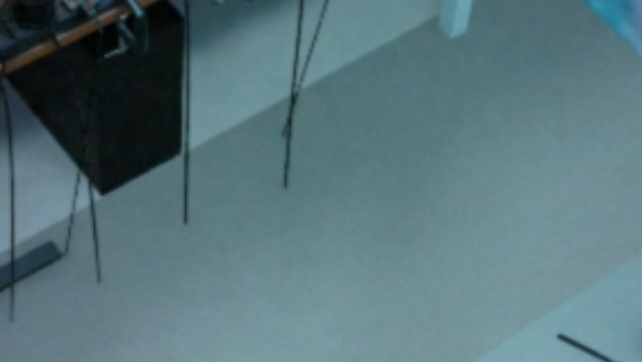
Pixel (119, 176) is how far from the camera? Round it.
Approximately 4.0 m.
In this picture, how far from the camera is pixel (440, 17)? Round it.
Approximately 4.3 m.
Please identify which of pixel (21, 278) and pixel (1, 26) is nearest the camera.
Pixel (1, 26).
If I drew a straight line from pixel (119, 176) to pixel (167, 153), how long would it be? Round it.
Approximately 0.1 m.
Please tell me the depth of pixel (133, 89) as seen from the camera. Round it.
Approximately 3.8 m.
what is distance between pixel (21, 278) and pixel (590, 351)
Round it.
Approximately 1.1 m.
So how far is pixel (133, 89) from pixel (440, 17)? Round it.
Approximately 0.8 m.
